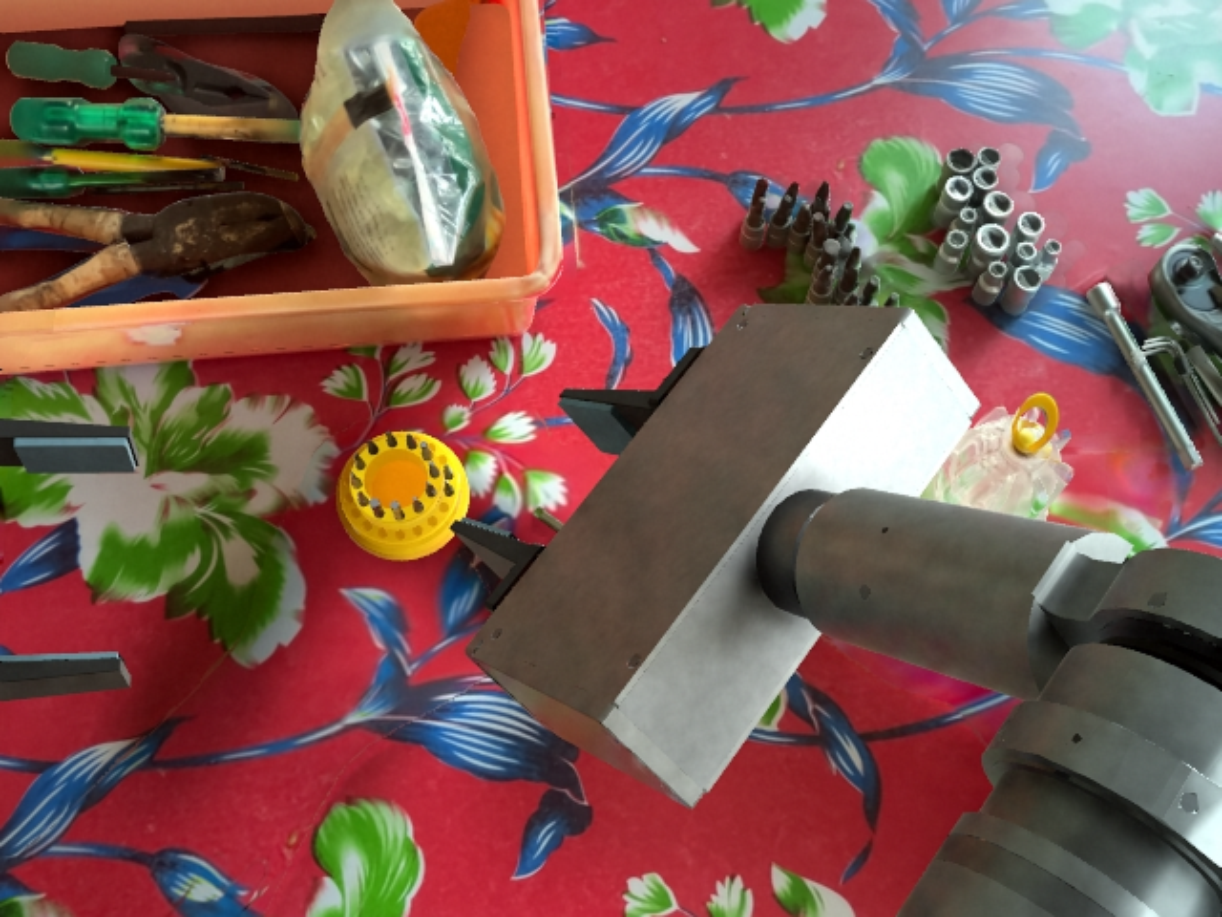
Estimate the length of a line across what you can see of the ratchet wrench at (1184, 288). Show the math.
Physical size ≈ 4.2 cm
Edge pixels: (1184, 244), (1184, 339)
Apparent size = 339 - 244 = 95 px
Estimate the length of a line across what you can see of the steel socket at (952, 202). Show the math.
Physical size ≈ 2.5 cm
Edge pixels: (941, 225), (965, 177)
Apparent size = √((965 - 941)² + (225 - 177)²) = 54 px
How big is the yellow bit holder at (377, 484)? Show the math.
Physical size ≈ 5.5 cm
Edge pixels: (336, 495), (469, 495)
Apparent size = 469 - 336 = 133 px
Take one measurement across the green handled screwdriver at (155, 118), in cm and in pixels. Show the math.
Physical size ≈ 2.1 cm
Edge pixels: (155, 101), (155, 148)
Apparent size = 148 - 101 = 47 px
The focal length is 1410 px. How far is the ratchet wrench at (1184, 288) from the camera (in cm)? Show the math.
Depth = focal length × physical size / apparent size = 1410 × 4.2 / 95 = 62.3 cm
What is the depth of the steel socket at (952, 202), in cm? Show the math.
Depth = focal length × physical size / apparent size = 1410 × 2.5 / 54 = 65.3 cm
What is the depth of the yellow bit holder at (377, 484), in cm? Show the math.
Depth = focal length × physical size / apparent size = 1410 × 5.5 / 133 = 58.3 cm
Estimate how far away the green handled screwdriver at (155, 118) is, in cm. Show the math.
Depth = focal length × physical size / apparent size = 1410 × 2.1 / 47 = 63.0 cm
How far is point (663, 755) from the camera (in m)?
0.381
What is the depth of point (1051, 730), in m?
0.266
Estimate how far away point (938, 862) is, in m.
0.270
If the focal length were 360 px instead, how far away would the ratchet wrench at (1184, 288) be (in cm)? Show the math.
Depth = focal length × physical size / apparent size = 360 × 4.2 / 95 = 15.9 cm
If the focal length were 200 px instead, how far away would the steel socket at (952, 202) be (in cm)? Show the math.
Depth = focal length × physical size / apparent size = 200 × 2.5 / 54 = 9.3 cm
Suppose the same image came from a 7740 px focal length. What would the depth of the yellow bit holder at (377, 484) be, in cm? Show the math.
Depth = focal length × physical size / apparent size = 7740 × 5.5 / 133 = 320.1 cm
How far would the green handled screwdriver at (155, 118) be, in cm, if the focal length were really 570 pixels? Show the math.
Depth = focal length × physical size / apparent size = 570 × 2.1 / 47 = 25.5 cm
